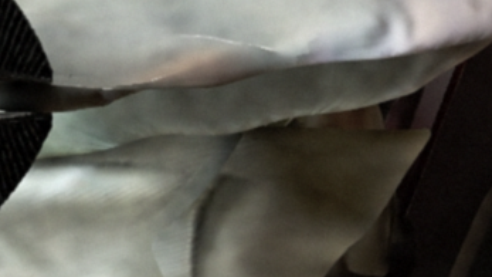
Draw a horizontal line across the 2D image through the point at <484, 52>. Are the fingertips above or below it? Below
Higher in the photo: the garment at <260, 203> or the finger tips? The finger tips
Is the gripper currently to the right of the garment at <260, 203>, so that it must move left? No
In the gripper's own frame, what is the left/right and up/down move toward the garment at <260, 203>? 76 millimetres to the right, 47 millimetres down
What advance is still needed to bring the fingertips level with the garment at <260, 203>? 75 millimetres
